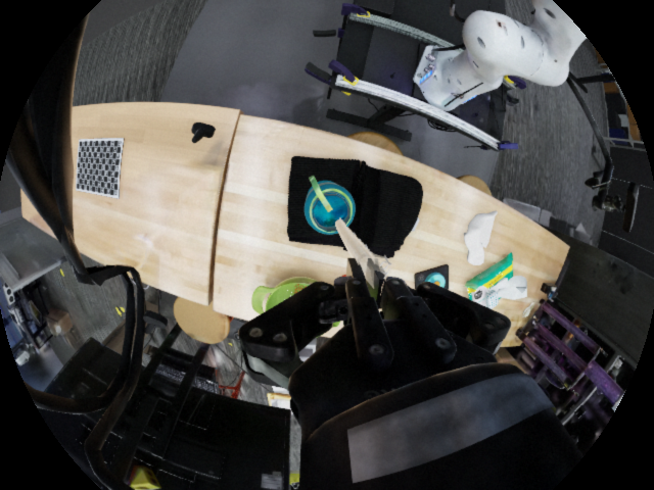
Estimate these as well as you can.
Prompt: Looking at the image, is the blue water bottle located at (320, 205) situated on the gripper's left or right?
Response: left

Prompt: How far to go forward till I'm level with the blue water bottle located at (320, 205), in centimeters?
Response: 30.1

